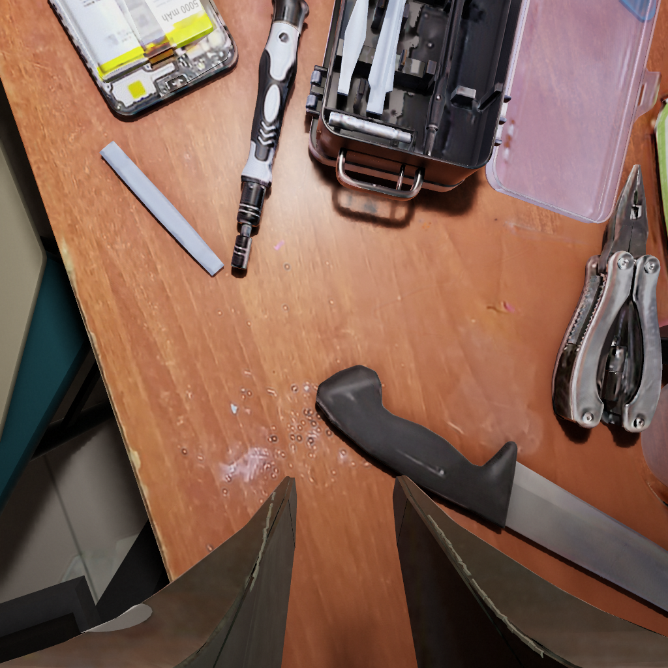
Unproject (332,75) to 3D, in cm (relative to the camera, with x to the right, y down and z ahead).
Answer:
(-0.1, -13.1, 22.9)

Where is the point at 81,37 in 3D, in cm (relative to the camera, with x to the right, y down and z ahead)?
(-12.7, -14.9, 22.7)

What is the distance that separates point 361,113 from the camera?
233 millimetres

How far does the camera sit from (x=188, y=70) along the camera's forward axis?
0.236 metres

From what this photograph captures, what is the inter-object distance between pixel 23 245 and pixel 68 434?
399 mm

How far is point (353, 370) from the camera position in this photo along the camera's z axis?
251 mm

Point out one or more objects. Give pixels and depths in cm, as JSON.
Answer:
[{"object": "silver folding multitool pliers", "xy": [603, 312], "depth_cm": 25.5}, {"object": "knife", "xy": [505, 504], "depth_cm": 26.3}]

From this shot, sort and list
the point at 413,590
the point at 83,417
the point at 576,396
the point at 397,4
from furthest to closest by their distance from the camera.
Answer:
the point at 83,417 > the point at 576,396 > the point at 397,4 > the point at 413,590

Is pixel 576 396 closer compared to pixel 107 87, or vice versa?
pixel 107 87

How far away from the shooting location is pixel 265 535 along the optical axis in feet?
0.281

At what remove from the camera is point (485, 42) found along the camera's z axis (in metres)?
0.238

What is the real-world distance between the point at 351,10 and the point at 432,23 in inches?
1.67

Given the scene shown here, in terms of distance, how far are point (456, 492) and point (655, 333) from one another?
0.146 m

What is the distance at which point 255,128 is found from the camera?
23.4 centimetres

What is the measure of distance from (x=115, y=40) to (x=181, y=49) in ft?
0.105

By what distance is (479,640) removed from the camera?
6.3cm

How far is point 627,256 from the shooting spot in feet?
0.833
